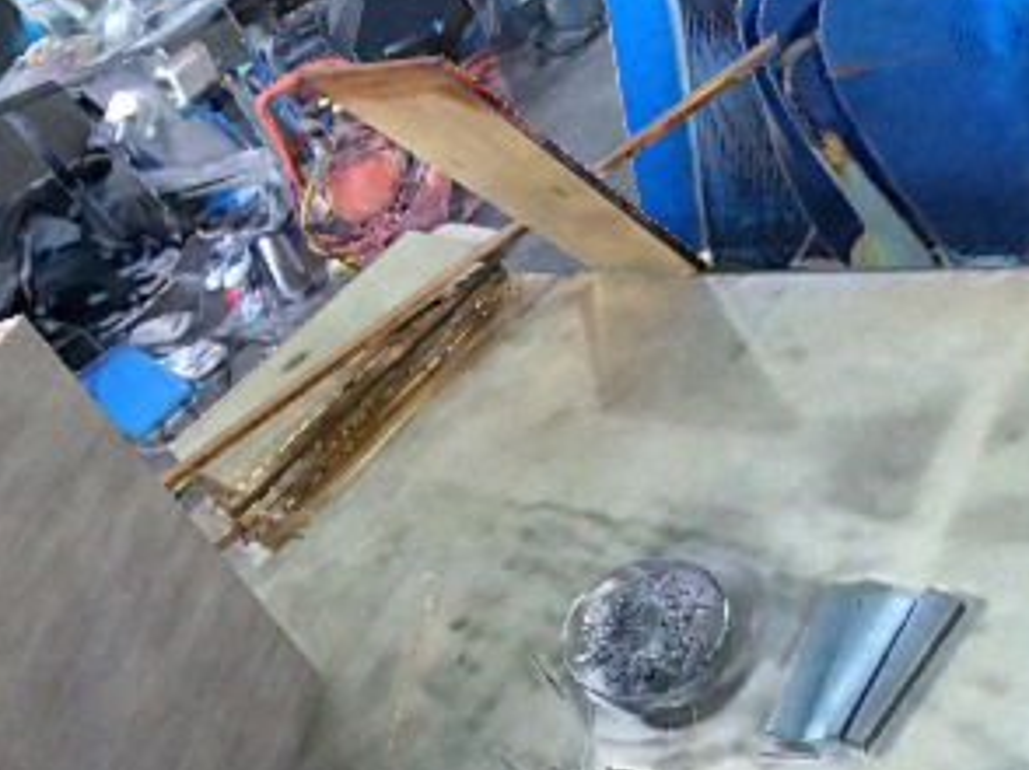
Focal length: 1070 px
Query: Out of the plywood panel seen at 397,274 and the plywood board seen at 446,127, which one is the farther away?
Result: The plywood panel
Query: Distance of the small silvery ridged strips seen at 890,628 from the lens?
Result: 66.3 cm
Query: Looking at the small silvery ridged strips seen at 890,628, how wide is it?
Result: 7.2 cm
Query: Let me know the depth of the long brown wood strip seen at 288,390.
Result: 115.2 cm
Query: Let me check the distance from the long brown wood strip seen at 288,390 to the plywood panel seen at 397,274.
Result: 21.3 cm
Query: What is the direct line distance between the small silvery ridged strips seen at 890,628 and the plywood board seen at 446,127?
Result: 54.8 cm
